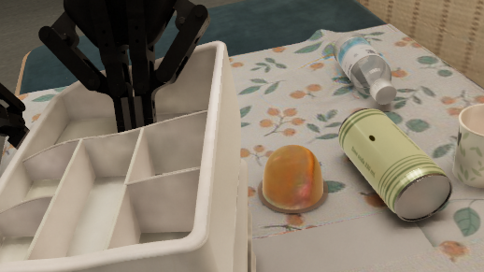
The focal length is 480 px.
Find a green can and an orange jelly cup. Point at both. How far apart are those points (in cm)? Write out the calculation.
Green can: pixel (402, 180), depth ≈ 49.4 cm
Orange jelly cup: pixel (297, 180), depth ≈ 54.3 cm
Gap across the image ≈ 9.7 cm
Depth gap = 54.3 − 49.4 = 4.9 cm
Distance = √(gap across the image² + depth gap²) = √(9.7² + 4.9²) = 10.9 cm
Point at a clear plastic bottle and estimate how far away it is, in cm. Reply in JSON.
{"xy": [347, 52], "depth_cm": 74.9}
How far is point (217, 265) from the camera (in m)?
0.23
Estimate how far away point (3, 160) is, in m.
0.74
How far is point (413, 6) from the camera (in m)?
1.02
